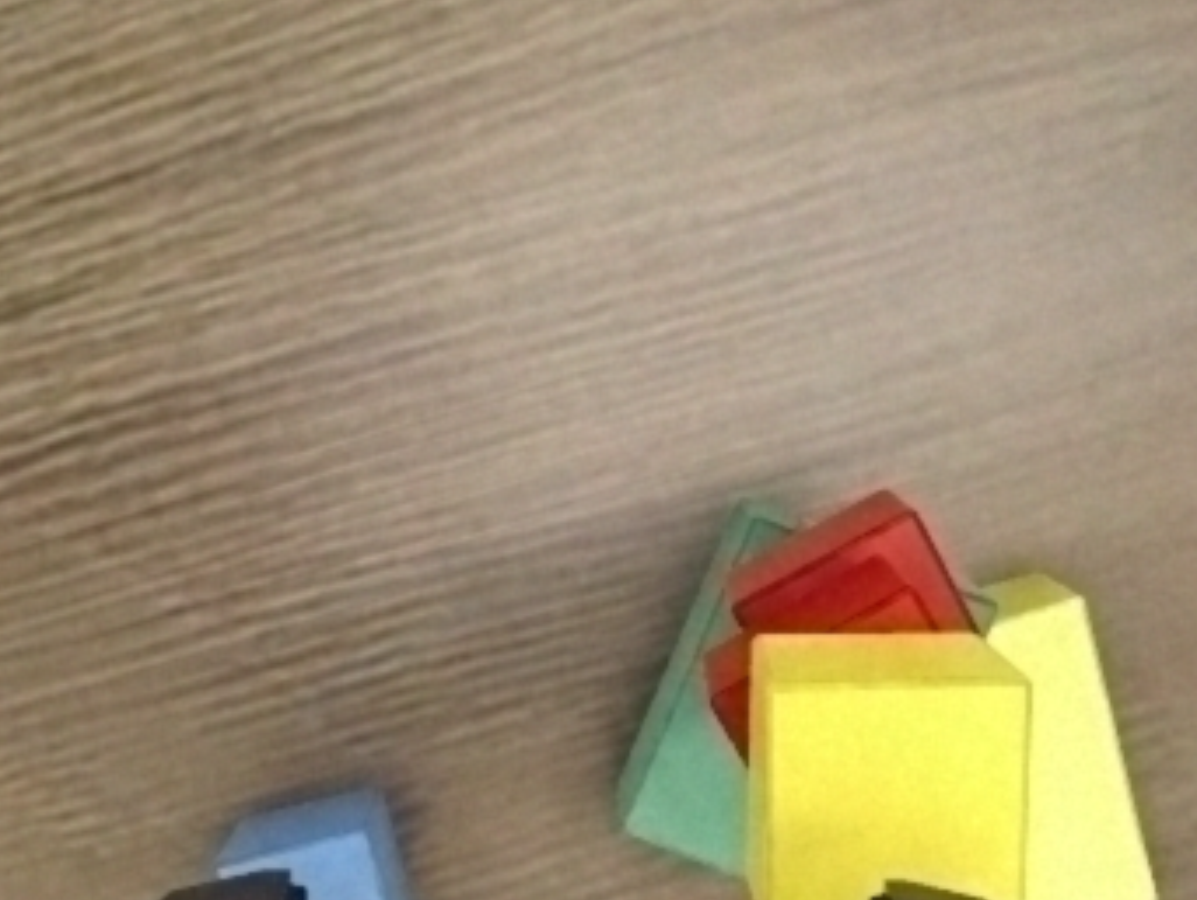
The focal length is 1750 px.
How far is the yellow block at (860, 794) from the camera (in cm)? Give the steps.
Real span ~ 3.2 cm
Edge pixels: (749, 794), (1028, 794)
Apparent span = 1028 - 749 = 279 px
Distance = focal length * real span / apparent span = 1750 * 3.2 / 279 = 20.1 cm
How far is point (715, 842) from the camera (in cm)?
30.8
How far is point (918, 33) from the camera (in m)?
0.313
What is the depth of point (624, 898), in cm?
34.1
